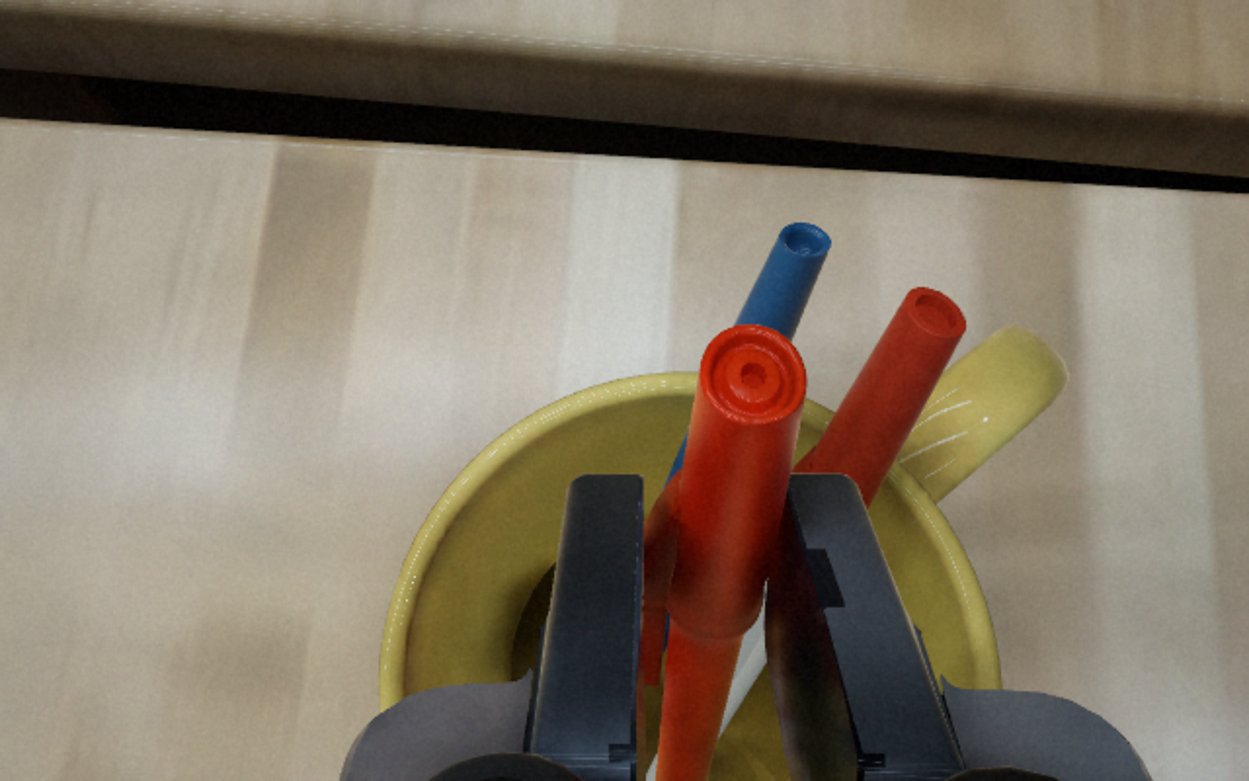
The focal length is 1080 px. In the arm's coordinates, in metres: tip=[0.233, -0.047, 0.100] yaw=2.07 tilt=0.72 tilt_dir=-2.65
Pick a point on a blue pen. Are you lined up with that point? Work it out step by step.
Blue pen: pixel (781, 274)
Where the gripper would land if it went straight down: (693, 567)
Gap right in the image ≈ 0.012 m
Gap up in the image ≈ 0.037 m
Image right, in the arm's axes = (cos(yaw), sin(yaw)) = (cos(2.07), sin(2.07)) = (-0.479, 0.878)
Image up, in the arm's axes = (-sin(yaw), cos(yaw)) = (-0.878, -0.479)
Move = gap right × image right + gap up × image up = 0.012 × (-0.479, 0.878) + 0.037 × (-0.878, -0.479) = (-0.038, -0.007) m
Goal = tip + move = (0.233, -0.047) + (-0.038, -0.007) = (0.195, -0.054) m
Distance to move = √((-0.038)² + (-0.007)²) = 0.039 m
Lined up (within 0.02 m)? 0.039 ≥ 0.02, so no
